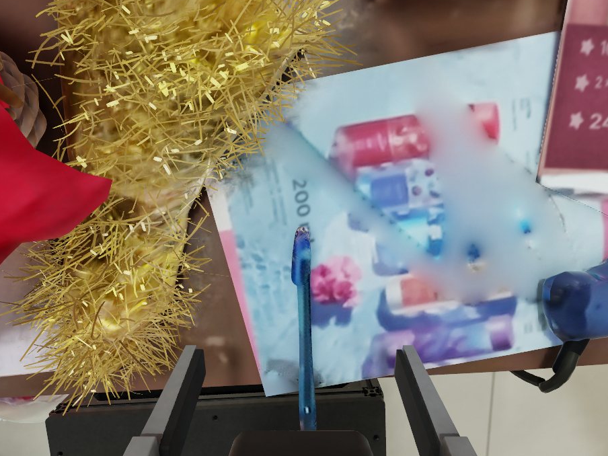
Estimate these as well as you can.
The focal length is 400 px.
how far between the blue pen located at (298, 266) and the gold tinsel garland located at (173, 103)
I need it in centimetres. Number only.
10.0
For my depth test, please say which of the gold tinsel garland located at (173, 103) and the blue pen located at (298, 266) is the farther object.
blue pen
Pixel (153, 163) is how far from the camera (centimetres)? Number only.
17.4
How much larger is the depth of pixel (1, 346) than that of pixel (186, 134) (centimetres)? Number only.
4.6
